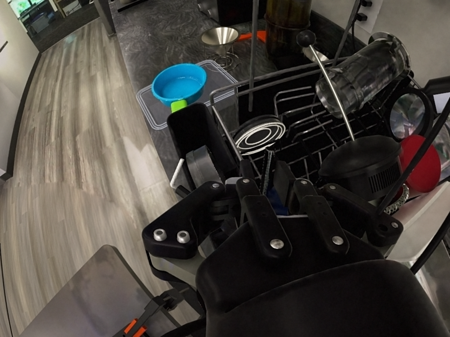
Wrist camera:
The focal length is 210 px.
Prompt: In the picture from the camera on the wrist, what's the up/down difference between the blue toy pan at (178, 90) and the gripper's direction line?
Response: up 1.9in

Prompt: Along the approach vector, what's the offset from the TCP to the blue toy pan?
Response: approx. 12.4in

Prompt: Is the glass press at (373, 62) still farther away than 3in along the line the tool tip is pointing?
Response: yep

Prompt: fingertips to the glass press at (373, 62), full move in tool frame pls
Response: right 7.4in, up 4.7in and forward 4.4in

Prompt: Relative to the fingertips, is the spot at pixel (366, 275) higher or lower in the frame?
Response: lower

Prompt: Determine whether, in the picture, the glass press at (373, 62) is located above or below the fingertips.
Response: above

